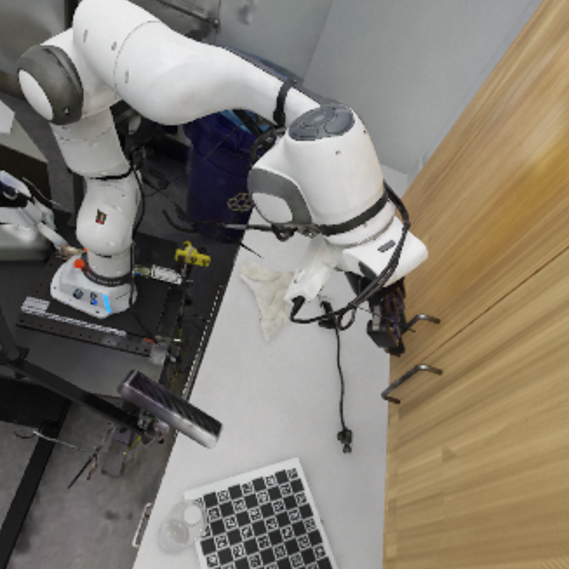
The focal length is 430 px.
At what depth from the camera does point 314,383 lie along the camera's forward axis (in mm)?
1226

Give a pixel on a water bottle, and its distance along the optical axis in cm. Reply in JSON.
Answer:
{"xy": [173, 528], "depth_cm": 67.0}

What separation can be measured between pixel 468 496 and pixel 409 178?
70.04 inches

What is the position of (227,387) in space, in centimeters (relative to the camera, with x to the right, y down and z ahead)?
(-15.6, 28.2, 112.8)

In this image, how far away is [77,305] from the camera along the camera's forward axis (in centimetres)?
114.7

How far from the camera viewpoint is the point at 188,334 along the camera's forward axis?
2168mm

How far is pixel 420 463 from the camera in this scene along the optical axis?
523 mm

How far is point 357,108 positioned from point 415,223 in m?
1.56

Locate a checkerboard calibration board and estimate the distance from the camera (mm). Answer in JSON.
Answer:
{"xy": [281, 562], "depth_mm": 892}

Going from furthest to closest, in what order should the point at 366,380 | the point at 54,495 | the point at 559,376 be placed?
the point at 54,495 > the point at 366,380 > the point at 559,376

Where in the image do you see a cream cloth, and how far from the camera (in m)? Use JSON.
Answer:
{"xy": [274, 281], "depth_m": 1.367}

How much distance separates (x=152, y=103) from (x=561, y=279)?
518mm

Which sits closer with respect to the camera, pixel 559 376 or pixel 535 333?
pixel 559 376

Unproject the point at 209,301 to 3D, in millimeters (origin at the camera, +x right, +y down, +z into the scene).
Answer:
(-413, 107, 2336)

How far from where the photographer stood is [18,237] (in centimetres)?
117.7

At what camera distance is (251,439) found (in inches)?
41.79

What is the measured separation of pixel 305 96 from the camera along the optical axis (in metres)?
0.59

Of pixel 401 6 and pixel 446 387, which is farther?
pixel 401 6

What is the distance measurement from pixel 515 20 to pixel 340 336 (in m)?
1.25

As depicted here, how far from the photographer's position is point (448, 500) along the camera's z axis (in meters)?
0.45
